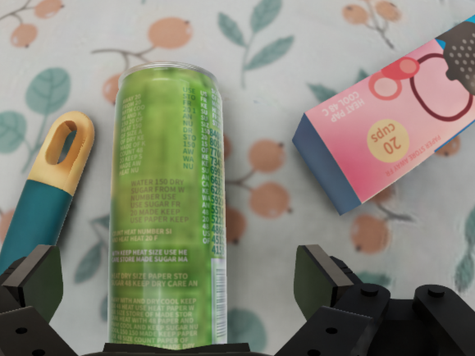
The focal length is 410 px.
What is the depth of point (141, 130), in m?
0.187
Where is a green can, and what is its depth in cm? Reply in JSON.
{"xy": [187, 141], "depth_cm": 18.5}
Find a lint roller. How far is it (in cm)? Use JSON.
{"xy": [24, 231], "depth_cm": 20.4}
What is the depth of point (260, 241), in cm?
21.7
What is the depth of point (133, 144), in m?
0.187
